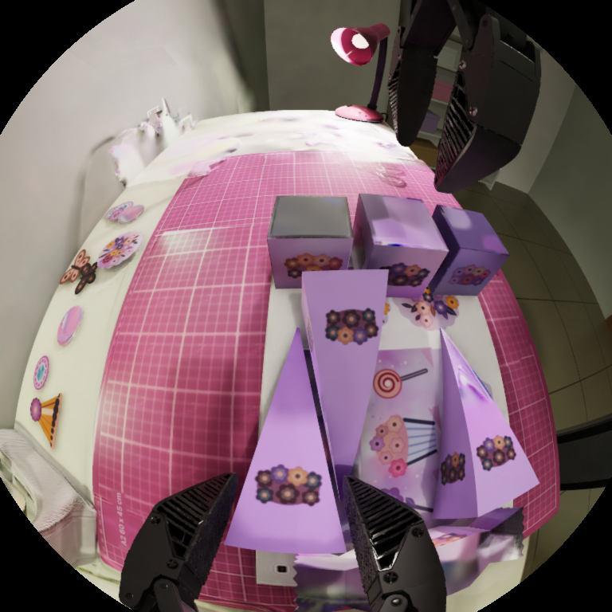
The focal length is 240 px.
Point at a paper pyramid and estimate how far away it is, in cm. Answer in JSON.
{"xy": [286, 453], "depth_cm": 11.1}
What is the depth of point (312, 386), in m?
0.167
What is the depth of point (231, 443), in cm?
14.7
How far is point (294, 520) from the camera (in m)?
0.081
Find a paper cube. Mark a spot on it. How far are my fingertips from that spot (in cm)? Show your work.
Where the fingertips would meet: pixel (289, 474), depth ~ 11.8 cm
Paper cube: pixel (317, 226), depth ~ 16.7 cm
Forward = object depth - fingertip depth = 16.7 - 11.8 = 4.9 cm
Right of the fingertips ~ 1.8 cm
Down from the fingertips ~ -15.6 cm
Total distance = sqrt(forward**2 + right**2 + down**2) = sqrt(4.9**2 + 1.8**2 + (-15.6)**2) = 16.5 cm
